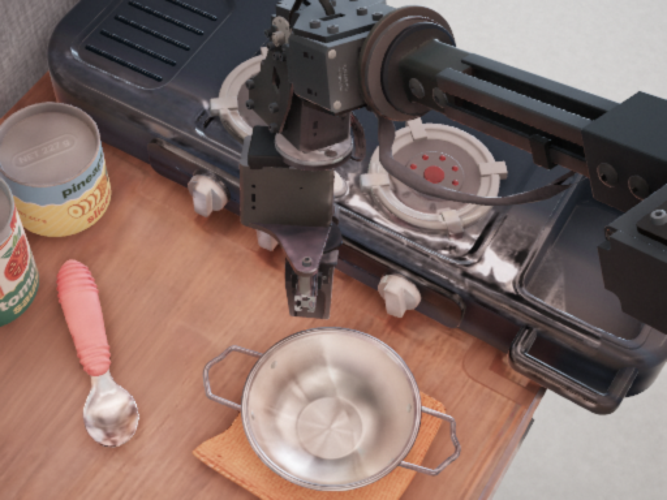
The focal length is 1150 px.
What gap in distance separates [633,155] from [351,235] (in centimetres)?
34.2

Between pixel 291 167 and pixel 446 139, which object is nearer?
pixel 291 167

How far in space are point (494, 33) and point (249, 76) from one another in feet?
3.550

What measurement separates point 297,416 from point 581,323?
6.73 inches

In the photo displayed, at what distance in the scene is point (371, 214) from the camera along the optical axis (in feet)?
2.298

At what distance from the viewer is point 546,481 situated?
137.5 centimetres

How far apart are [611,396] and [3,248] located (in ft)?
1.147

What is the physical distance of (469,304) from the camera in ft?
2.222

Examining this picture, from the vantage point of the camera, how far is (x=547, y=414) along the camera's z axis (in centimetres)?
142.2

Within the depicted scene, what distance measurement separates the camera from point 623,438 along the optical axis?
1.409 metres

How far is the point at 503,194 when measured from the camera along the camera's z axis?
28.02 inches

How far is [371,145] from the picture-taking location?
72.9cm

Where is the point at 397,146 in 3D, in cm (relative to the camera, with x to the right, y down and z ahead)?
(4.1, -6.5, 72.3)

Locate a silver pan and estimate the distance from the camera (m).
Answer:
(315,416), 0.663 m

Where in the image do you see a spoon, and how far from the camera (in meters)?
[99, 421], 0.663 meters

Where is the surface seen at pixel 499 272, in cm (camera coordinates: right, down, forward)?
(9.8, 1.3, 67.6)

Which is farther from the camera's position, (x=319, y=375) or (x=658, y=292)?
(x=319, y=375)

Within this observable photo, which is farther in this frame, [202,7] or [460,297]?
[202,7]

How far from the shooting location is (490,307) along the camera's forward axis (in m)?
0.669
